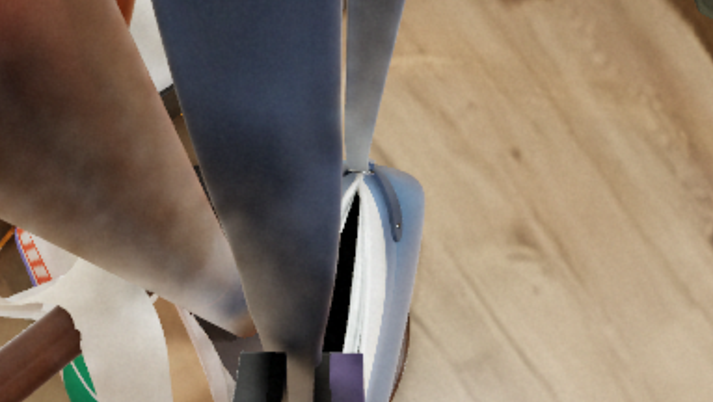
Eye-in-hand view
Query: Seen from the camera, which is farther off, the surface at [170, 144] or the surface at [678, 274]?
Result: The surface at [678, 274], I'd say.
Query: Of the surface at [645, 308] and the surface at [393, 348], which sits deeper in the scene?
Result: The surface at [645, 308] lies farther out.
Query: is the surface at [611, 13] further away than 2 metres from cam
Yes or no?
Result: no
